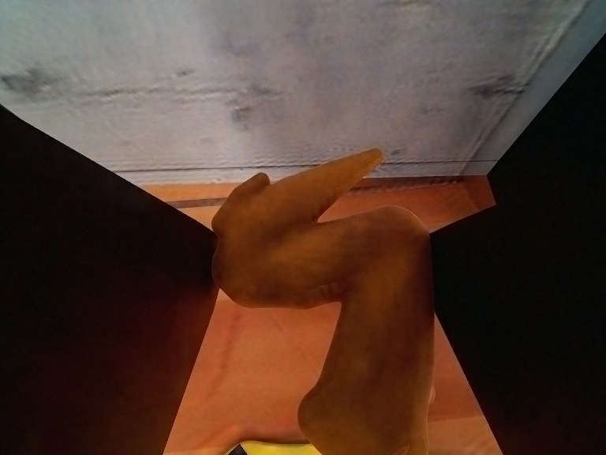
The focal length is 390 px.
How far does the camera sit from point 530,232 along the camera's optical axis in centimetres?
5.3

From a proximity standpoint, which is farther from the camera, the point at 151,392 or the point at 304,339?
the point at 304,339

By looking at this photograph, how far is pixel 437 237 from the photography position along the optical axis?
87 mm

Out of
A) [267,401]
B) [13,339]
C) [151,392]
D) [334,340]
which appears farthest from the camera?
[267,401]

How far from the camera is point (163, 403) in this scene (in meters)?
0.062

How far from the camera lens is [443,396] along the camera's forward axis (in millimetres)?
169

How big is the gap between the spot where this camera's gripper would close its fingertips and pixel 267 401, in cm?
10.0

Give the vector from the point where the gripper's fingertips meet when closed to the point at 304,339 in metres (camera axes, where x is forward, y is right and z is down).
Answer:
(0.080, -0.003, 0.045)

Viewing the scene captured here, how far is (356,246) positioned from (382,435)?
0.036 meters

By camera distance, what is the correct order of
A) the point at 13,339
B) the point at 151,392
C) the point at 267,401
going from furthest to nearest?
1. the point at 267,401
2. the point at 151,392
3. the point at 13,339

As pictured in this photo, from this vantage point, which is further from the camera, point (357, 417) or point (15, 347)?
point (357, 417)

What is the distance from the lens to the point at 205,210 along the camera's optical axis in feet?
0.670

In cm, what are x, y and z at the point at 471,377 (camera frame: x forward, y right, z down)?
(7.2, 3.1, 2.8)

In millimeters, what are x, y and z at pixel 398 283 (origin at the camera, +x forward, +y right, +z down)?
(82, 20, 12)

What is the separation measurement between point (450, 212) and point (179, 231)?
169 mm

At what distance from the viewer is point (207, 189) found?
0.686 ft

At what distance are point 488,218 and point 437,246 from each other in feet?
0.076

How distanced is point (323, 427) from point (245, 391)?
107 millimetres

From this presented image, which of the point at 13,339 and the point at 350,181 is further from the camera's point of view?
the point at 350,181

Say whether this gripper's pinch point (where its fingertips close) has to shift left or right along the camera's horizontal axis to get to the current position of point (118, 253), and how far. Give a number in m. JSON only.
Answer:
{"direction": "left", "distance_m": 0.026}

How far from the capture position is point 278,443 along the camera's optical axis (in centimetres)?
16.2

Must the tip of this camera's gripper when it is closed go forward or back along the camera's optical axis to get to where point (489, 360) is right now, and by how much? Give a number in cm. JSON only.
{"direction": "back", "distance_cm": 3.2}

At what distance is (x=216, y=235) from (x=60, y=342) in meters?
0.056

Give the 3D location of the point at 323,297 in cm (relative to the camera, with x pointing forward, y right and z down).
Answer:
(8.7, 0.5, 1.6)

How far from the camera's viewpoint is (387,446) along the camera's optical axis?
7.0cm

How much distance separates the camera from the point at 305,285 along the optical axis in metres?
0.085

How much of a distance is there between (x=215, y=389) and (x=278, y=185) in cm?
11.8
